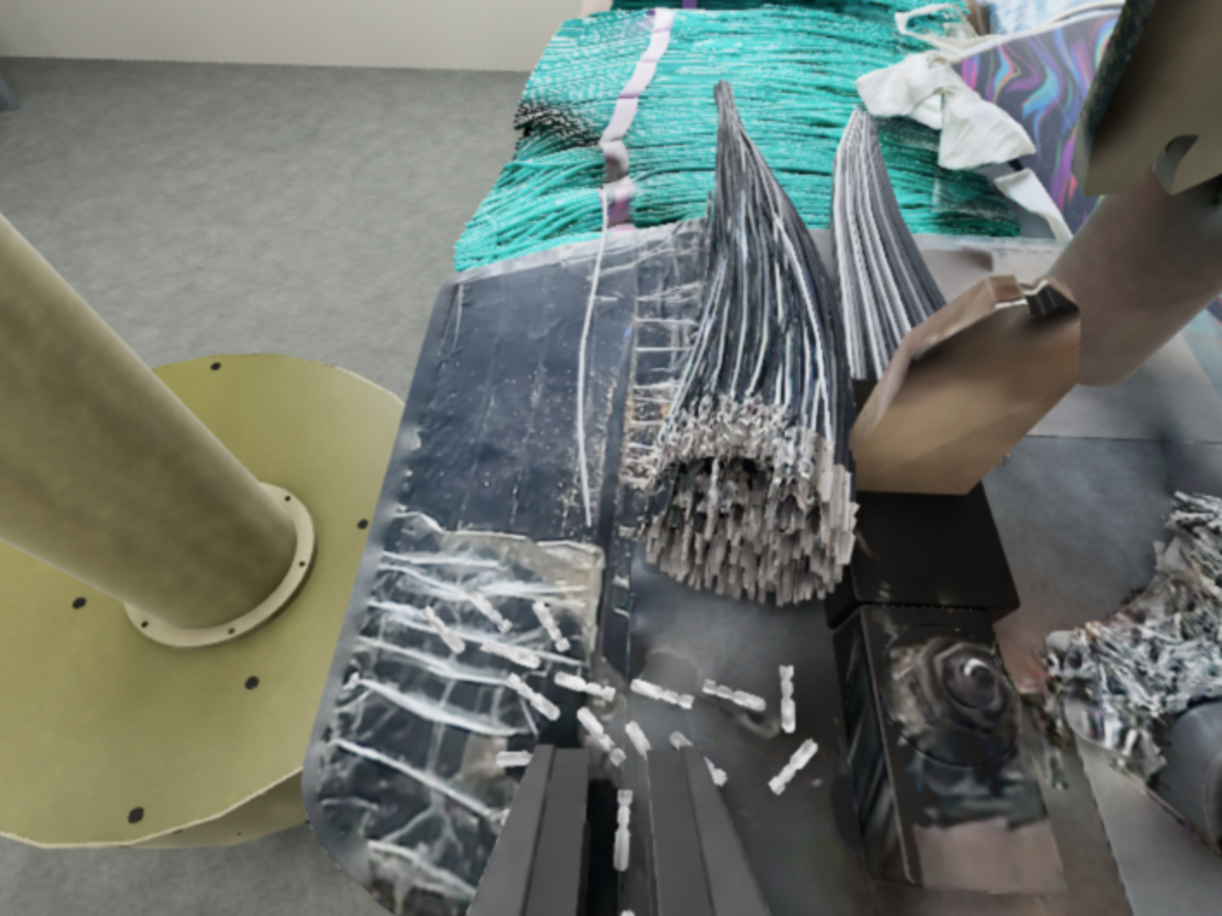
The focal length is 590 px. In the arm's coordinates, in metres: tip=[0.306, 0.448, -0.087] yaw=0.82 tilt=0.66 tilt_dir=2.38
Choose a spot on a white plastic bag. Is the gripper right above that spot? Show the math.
White plastic bag: at (901, 92)
Where the gripper would land: (617, 803)
Gap right in the picture ≈ 0.154 m
Gap up in the picture ≈ 0.341 m
Picture right, in the arm's axes = (cos(yaw), sin(yaw)) = (cos(0.82), sin(0.82)) = (0.682, 0.731)
Picture up, in the arm's axes = (-sin(yaw), cos(yaw)) = (-0.731, 0.682)
Move = gap right * picture right + gap up * picture up = 0.154 * (0.682, 0.731) + 0.341 * (-0.731, 0.682) = (-0.144, 0.345) m
Goal = tip + move = (0.306, 0.448) + (-0.144, 0.345) = (0.162, 0.793) m
Distance to move = sqrt((-0.144)^2 + 0.345^2) = 0.374 m
Lined up (within 0.02 m)? 0.374 >= 0.02, so no
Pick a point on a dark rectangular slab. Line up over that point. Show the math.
Dark rectangular slab: at (521, 481)
Where the gripper would land: (617, 803)
Gap right in the picture ≈ -0.031 m
Gap up in the picture ≈ 0.092 m
Picture right, in the arm's axes = (cos(yaw), sin(yaw)) = (cos(0.82), sin(0.82)) = (0.682, 0.731)
Picture up, in the arm's axes = (-sin(yaw), cos(yaw)) = (-0.731, 0.682)
Move = gap right * picture right + gap up * picture up = -0.031 * (0.682, 0.731) + 0.092 * (-0.731, 0.682) = (-0.088, 0.040) m
Goal = tip + move = (0.306, 0.448) + (-0.088, 0.040) = (0.218, 0.488) m
Distance to move = sqrt((-0.088)^2 + 0.040^2) = 0.097 m
Lined up to begin with (within 0.02 m)? 0.097 >= 0.02, so no
